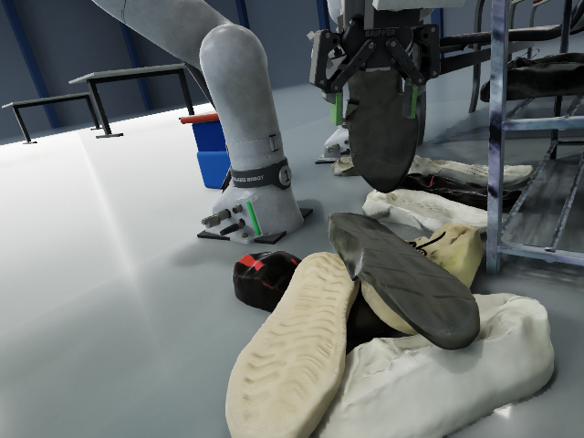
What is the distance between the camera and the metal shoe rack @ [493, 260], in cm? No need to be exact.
The camera depth at the metal shoe rack @ [493, 260] is 48 centimeters.
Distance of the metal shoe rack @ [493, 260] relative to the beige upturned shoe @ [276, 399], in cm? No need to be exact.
The distance separating the beige upturned shoe @ [276, 399] and the metal shoe rack @ [493, 260] is roughly 35 centimeters.
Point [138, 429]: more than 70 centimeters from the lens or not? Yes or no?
No
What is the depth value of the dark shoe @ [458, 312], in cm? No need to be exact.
The camera's distance to the dark shoe @ [458, 312] comes out to 31 centimeters.
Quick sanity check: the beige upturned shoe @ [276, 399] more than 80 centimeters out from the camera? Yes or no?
No
